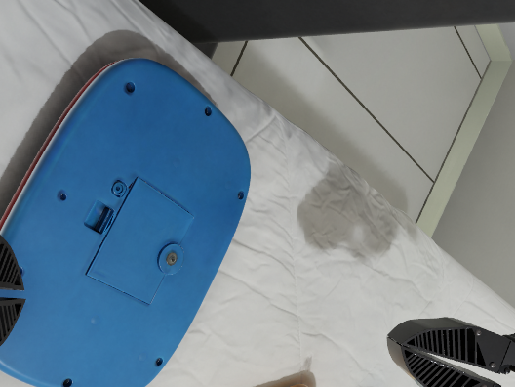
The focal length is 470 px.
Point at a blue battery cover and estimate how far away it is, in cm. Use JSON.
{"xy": [152, 215], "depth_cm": 24.8}
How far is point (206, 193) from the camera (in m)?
0.269
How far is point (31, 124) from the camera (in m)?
0.228
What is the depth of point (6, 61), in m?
0.215
